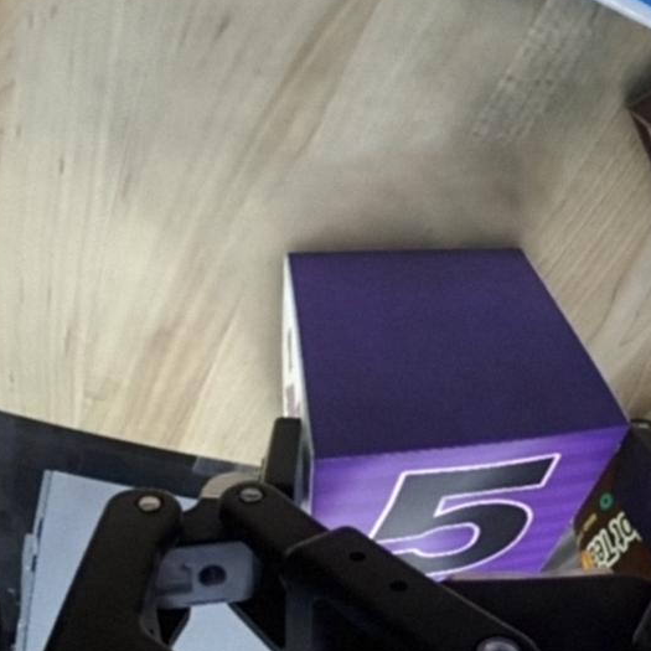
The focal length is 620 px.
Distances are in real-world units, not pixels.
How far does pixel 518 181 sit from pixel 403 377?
80 millimetres

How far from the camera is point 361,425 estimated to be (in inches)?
5.44

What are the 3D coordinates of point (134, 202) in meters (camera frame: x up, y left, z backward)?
(0.036, 0.057, -0.174)

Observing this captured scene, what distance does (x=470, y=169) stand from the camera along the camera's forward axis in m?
0.18

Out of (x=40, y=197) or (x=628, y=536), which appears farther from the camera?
(x=628, y=536)

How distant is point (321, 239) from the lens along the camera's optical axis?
0.19 metres

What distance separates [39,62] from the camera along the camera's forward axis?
0.467ft

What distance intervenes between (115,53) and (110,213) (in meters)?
0.05

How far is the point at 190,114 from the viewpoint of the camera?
0.522 feet

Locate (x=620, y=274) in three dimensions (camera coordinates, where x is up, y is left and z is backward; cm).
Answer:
(1.9, -11.2, -21.6)

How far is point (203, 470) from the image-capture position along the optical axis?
166.0cm

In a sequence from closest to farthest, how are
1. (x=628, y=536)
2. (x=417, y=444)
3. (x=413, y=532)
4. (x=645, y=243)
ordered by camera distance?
1. (x=417, y=444)
2. (x=413, y=532)
3. (x=645, y=243)
4. (x=628, y=536)

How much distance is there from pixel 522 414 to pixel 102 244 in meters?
0.13

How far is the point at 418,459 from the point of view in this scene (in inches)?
5.34

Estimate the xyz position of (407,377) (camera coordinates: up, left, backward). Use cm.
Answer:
(-1.3, -2.0, -15.1)

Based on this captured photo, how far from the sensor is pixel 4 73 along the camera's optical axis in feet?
0.47

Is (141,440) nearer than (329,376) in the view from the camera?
No

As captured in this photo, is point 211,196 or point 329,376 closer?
point 329,376

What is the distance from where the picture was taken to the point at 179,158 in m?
0.17

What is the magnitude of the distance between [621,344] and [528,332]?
0.10 meters

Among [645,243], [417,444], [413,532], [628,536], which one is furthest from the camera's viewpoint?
[628,536]

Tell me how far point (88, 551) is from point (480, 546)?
0.12 m
